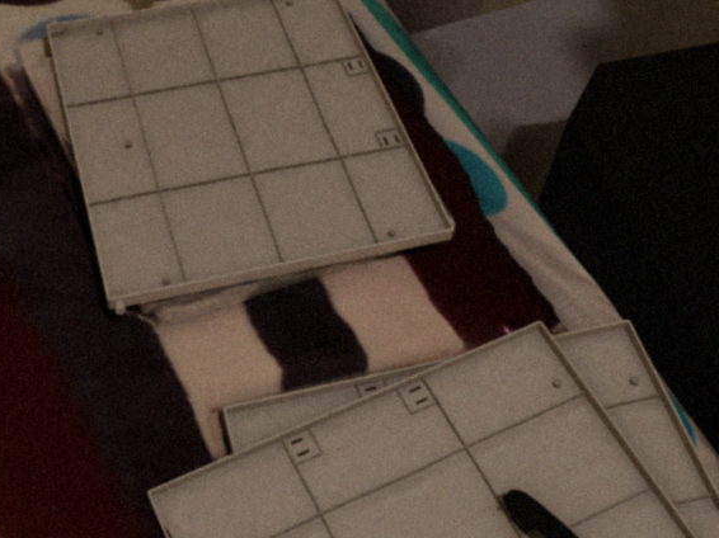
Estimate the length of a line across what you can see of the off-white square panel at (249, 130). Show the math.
Physical size ≈ 24.7 cm
Endpoints: (77, 169), (389, 99)
Size in the image = √((389 − 77)² + (169 − 99)²) = 320 px
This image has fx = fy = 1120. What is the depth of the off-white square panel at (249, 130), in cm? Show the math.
Distance = focal length × physical size ÷ size in the image = 1120 × 24.7 ÷ 320 = 86.5 cm
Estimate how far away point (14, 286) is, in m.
0.77
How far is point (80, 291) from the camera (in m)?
0.77
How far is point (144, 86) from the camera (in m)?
0.88
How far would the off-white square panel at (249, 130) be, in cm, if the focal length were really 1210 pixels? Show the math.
Distance = focal length × physical size ÷ size in the image = 1210 × 24.7 ÷ 320 = 93.4 cm
